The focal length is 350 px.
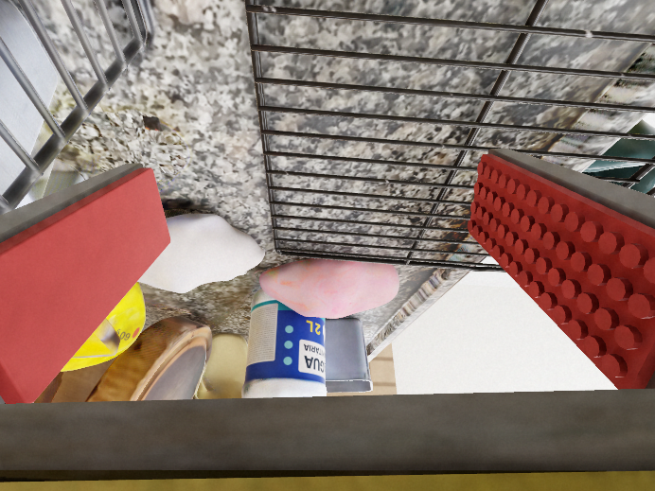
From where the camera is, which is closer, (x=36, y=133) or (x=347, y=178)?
(x=36, y=133)

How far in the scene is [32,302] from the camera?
0.049 metres

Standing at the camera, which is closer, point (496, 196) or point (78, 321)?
point (78, 321)

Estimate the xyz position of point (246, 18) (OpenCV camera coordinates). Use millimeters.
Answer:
(-46, -126, 198)

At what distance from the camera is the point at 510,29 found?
7.70 inches

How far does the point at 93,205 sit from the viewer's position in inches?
2.53

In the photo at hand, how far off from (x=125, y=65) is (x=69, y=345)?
0.620 feet

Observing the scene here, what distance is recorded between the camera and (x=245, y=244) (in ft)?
1.200

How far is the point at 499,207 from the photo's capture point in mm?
80

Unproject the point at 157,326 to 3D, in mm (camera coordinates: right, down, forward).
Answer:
(-244, 117, 487)

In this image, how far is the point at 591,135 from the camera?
0.252 meters

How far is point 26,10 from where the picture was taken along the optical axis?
130 mm

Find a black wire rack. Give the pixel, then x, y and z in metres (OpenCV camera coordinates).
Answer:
(537, 9), at (0.108, -0.121, 0.190)

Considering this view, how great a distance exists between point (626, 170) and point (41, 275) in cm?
110.4

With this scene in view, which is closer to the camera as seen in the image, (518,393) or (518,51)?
(518,393)

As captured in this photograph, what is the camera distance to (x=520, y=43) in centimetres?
20.4

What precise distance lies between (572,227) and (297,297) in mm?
396
